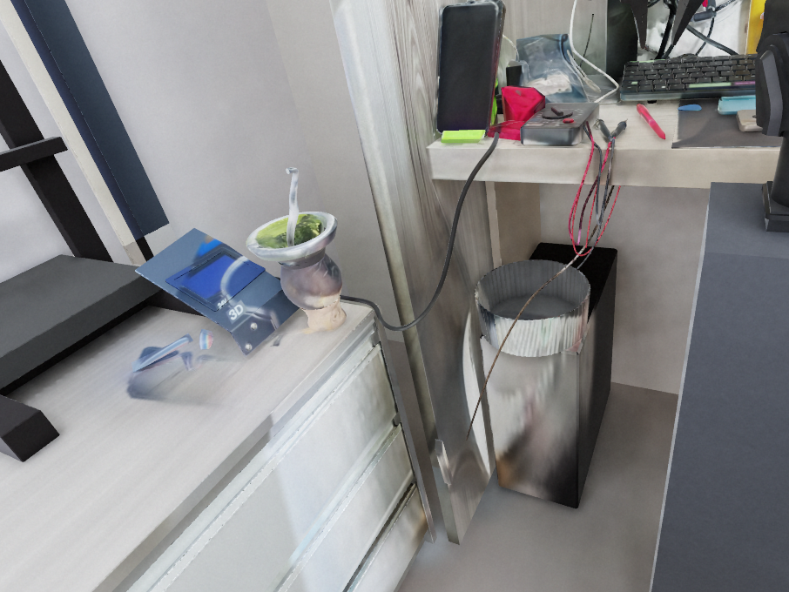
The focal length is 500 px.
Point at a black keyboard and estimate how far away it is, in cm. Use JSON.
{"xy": [740, 77], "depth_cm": 68.6}
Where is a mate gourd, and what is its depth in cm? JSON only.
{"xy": [313, 285], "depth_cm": 61.9}
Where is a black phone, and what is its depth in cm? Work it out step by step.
Position in the image: (466, 60)
Endpoints: (438, 65), (498, 68)
Size in pixels = sqrt((498 - 438)^2 + (68 - 65)^2) = 60 px
True size ≈ 8.4 cm
Distance = focal length * true size / size in pixels = 500 * 8.4 / 60 = 70.0 cm
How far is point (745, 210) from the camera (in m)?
0.416
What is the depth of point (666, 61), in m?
0.778
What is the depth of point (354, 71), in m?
0.546
